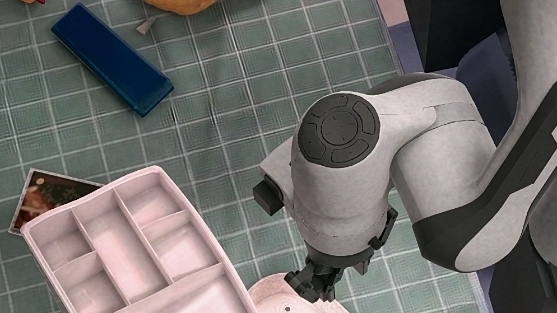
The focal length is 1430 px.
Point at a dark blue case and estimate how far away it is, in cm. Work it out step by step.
Pixel: (151, 84)
Edges: (66, 13), (159, 102)
Size in the image = √((159 − 66)² + (102 − 13)²) = 129 px
Actual size ≈ 16.1 cm
Depth = focal length × actual size ÷ size in the image = 1430 × 16.1 ÷ 129 = 178.5 cm
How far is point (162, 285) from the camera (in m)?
1.43
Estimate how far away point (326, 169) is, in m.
1.20
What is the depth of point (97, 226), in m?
1.45
